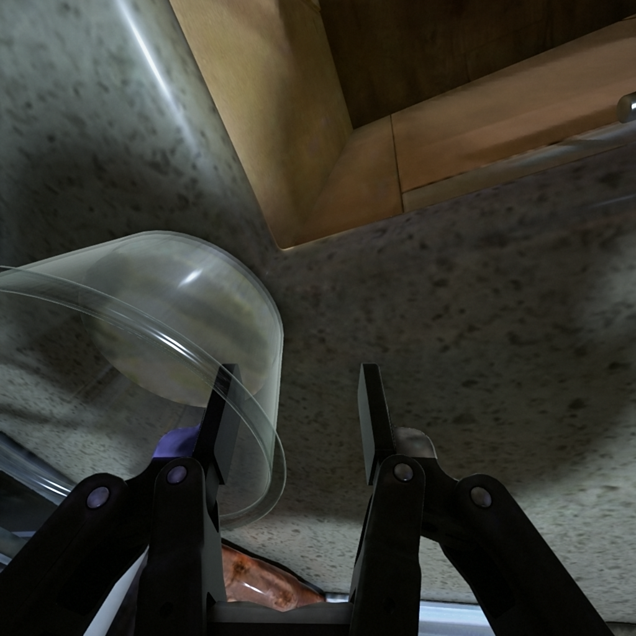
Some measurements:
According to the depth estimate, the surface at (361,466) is 228 mm from the camera.
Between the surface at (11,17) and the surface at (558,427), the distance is 283 mm.
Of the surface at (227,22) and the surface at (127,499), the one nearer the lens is the surface at (127,499).
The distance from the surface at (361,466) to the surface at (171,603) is 180 mm.
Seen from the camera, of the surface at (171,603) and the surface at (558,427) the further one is the surface at (558,427).
